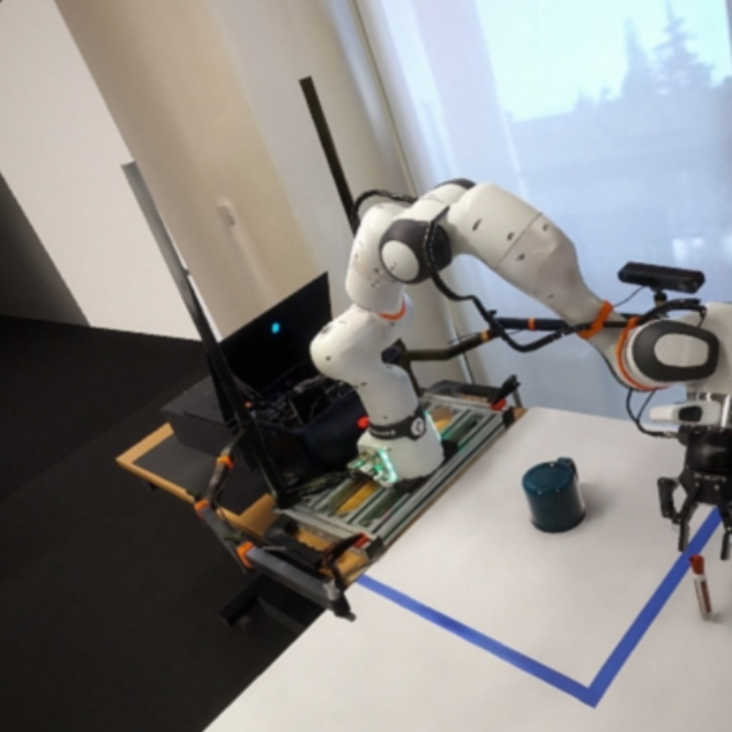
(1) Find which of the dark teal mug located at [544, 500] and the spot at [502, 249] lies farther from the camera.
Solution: The dark teal mug located at [544, 500] is further away.
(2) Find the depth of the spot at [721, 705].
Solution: 35.0 inches.
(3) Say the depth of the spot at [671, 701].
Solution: 36.0 inches, roughly.
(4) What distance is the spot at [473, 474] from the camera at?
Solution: 59.3 inches, roughly.
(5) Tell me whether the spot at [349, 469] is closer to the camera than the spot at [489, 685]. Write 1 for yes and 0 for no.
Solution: 0
